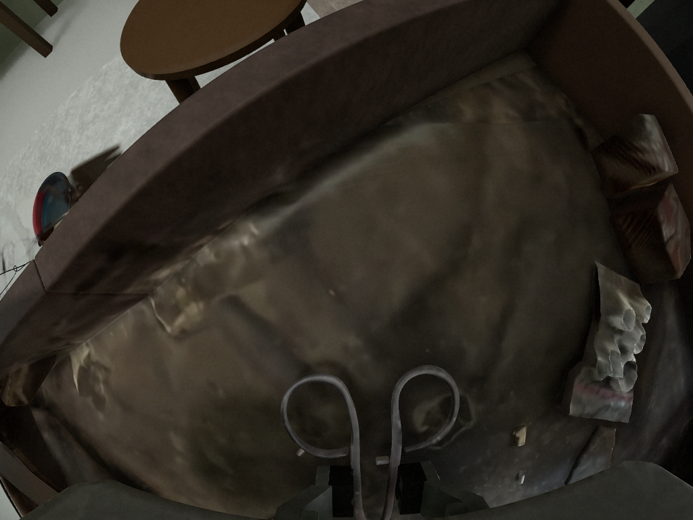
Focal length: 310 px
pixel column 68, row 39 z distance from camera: 83 centimetres.
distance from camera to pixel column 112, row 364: 15 centimetres.
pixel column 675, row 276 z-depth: 10 centimetres.
